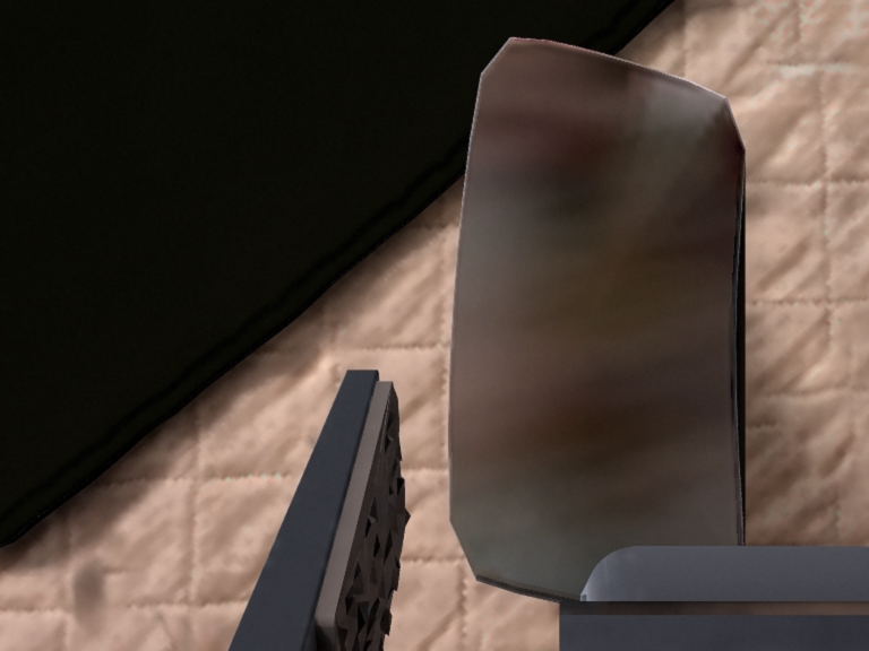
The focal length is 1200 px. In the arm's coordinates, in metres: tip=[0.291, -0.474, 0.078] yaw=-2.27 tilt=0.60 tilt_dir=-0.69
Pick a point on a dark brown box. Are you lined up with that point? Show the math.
Dark brown box: pixel (650, 309)
Where the gripper would land if lowered vertically: (655, 452)
Offset right in the picture ≈ -0.001 m
Offset up in the picture ≈ 0.023 m
Picture right, in the arm's axes = (cos(yaw), sin(yaw)) = (cos(-2.27), sin(-2.27)) = (-0.644, -0.765)
Picture up, in the arm's axes = (-sin(yaw), cos(yaw)) = (0.765, -0.644)
Move = offset right × picture right + offset up × picture up = -0.001 × (-0.644, -0.765) + 0.023 × (0.765, -0.644) = (0.018, -0.014) m
Goal = tip + move = (0.291, -0.474) + (0.018, -0.014) = (0.309, -0.488) m
Length of the move = √(0.018² + (-0.014)²) = 0.023 m
Lined up (within 0.02 m)? 0.023 ≥ 0.02, so no
